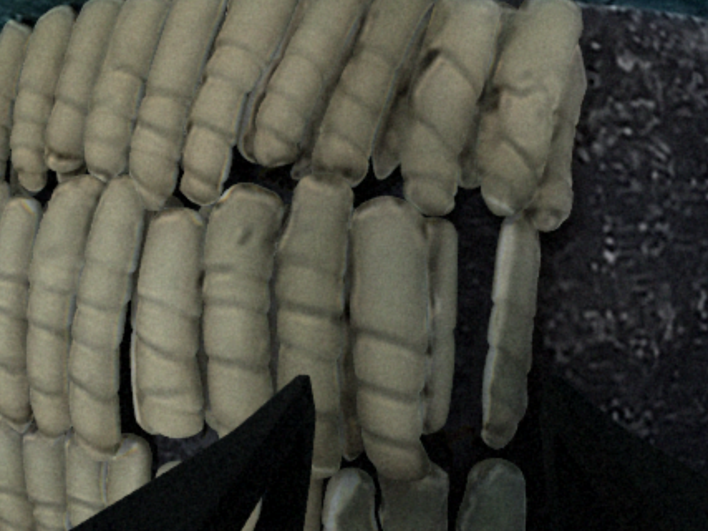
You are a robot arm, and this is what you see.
| end effector tip to the dough roll near x=388, y=266 distance (mm) | 48 |
| end effector tip to the spot at x=685, y=194 distance (mm) | 147 |
| end effector tip to the spot at x=128, y=120 distance (mm) | 153 |
| end effector tip to the spot at x=650, y=88 distance (mm) | 172 |
